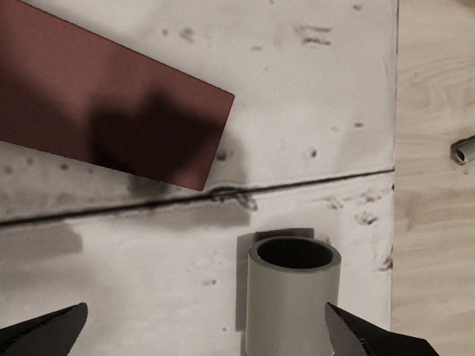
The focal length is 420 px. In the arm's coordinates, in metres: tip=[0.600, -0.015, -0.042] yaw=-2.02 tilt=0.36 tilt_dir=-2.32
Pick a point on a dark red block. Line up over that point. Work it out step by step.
Dark red block: pixel (42, 63)
Going straight down, the gripper lands at: (173, 243)
Gap right in the image: about -0.038 m
Gap up in the image: about 0.064 m
Image right, in the arm's axes = (cos(yaw), sin(yaw)) = (cos(-2.02), sin(-2.02)) = (-0.434, -0.901)
Image up, in the arm's axes = (-sin(yaw), cos(yaw)) = (0.901, -0.434)
Move = gap right * image right + gap up * image up = -0.038 * (-0.434, -0.901) + 0.064 * (0.901, -0.434) = (0.074, 0.006) m
New position = tip + move = (0.600, -0.015) + (0.074, 0.006) = (0.674, -0.009) m
Length of the move = sqrt(0.074^2 + 0.006^2) = 0.074 m
Lined up to begin with (within 0.02 m)? 0.074 >= 0.02, so no
